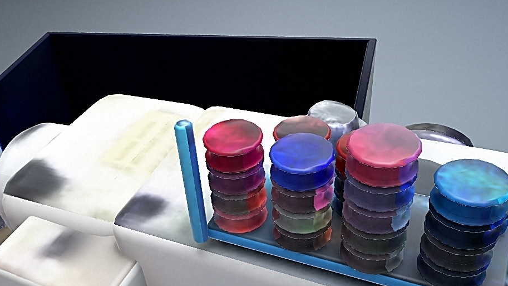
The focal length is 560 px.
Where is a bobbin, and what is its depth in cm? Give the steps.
Location: (460, 180)
Endpoints: (434, 179), (507, 204)
Size in pixels = sqrt((507 - 434)^2 + (204 - 179)^2) = 77 px
Real size ≈ 2.1 cm
Distance = focal length * real size / size in pixels = 560 * 2.1 / 77 = 15.3 cm
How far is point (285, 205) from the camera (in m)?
0.177
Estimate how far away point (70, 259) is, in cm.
23.6
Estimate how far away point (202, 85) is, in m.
1.040
